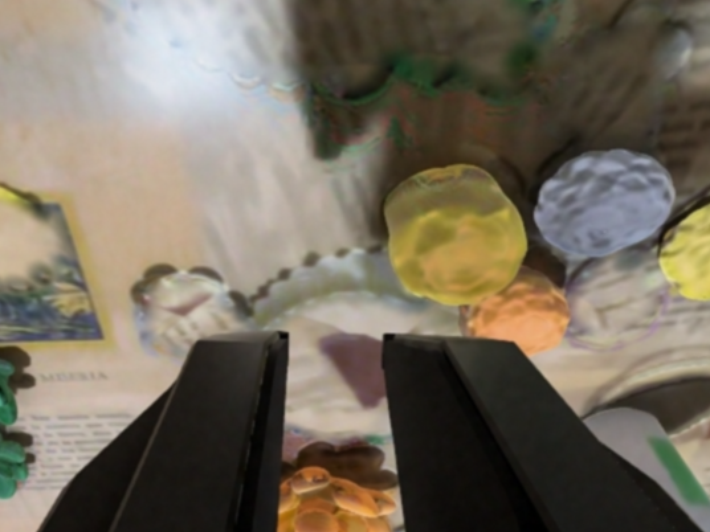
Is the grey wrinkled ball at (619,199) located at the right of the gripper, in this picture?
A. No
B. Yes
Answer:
B.
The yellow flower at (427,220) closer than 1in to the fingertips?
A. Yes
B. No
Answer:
B.
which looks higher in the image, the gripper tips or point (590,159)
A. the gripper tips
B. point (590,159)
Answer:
B.
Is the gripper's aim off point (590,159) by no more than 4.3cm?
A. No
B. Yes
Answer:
A.
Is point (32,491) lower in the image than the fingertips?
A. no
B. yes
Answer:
B.
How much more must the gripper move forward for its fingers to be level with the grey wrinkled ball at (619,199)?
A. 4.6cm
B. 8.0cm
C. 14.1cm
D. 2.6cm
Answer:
D.
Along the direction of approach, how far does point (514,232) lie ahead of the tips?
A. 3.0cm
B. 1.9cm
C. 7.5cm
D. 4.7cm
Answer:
A.
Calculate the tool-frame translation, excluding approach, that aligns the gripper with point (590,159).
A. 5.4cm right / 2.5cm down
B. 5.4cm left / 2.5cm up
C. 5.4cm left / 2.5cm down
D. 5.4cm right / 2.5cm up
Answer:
D.
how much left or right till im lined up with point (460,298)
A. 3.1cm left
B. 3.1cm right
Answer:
B.
